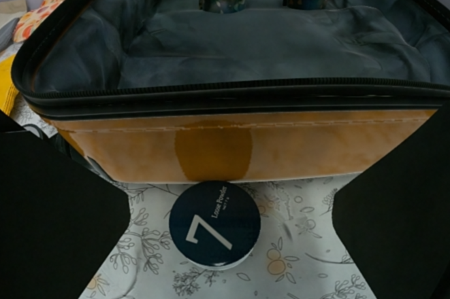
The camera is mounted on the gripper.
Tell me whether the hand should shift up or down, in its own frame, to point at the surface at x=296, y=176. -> down
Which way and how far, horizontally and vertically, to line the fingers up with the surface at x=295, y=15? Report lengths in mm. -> 94 mm to the right and 124 mm up
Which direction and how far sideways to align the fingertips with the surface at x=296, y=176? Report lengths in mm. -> 48 mm to the right
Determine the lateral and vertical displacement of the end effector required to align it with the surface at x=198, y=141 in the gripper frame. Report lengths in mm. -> 15 mm to the left and 2 mm up
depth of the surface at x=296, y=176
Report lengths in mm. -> 169 mm
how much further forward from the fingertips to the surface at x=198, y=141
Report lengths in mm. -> 49 mm
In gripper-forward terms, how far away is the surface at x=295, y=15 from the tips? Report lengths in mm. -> 286 mm
